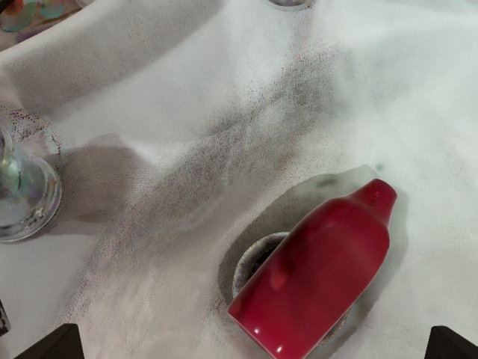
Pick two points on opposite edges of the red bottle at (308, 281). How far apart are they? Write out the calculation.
Real span ≈ 18.0 cm
Edge pixels: (255, 343), (392, 187)
Span in the image = √((392 − 255)² + (343 − 187)²) = 208 px
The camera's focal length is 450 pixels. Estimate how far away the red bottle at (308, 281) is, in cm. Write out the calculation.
Depth = focal length × real span ÷ span in the image = 450 × 18.0 ÷ 208 = 38.9 cm
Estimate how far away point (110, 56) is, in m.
0.28
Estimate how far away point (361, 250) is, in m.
0.38
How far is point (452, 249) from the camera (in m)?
0.41
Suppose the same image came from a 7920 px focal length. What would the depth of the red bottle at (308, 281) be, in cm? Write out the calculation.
Depth = focal length × real span ÷ span in the image = 7920 × 18.0 ÷ 208 = 685.4 cm
